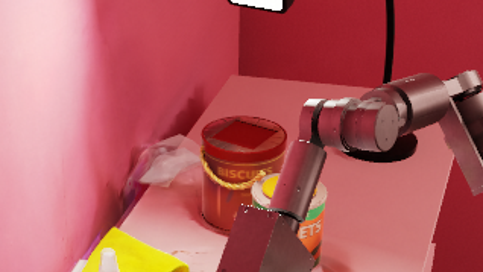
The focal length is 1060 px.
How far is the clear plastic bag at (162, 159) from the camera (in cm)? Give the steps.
Real size ~ 6.5 cm
Opposite edges: (153, 146), (174, 178)
Size in pixels = sqrt((174 - 153)**2 + (178 - 146)**2) = 38 px
Distance from the camera = focal length * real size / size in pixels = 1060 * 6.5 / 38 = 181.3 cm
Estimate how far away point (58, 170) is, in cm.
142.9
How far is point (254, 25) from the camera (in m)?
2.403
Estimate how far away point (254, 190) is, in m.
1.475
